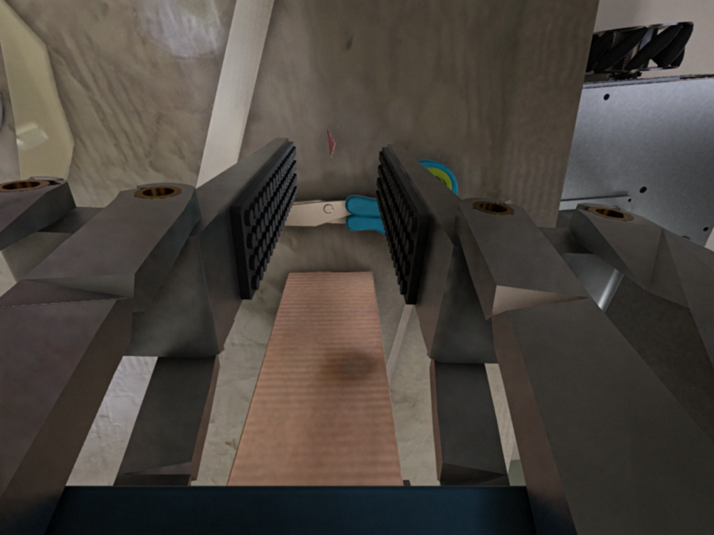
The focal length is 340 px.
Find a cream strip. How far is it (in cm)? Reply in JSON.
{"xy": [56, 143], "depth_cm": 17.7}
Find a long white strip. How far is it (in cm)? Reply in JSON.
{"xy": [242, 74], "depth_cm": 16.4}
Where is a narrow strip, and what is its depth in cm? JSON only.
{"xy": [395, 347], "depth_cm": 25.2}
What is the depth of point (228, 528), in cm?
1.8
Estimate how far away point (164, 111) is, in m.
0.173
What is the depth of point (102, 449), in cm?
30.4
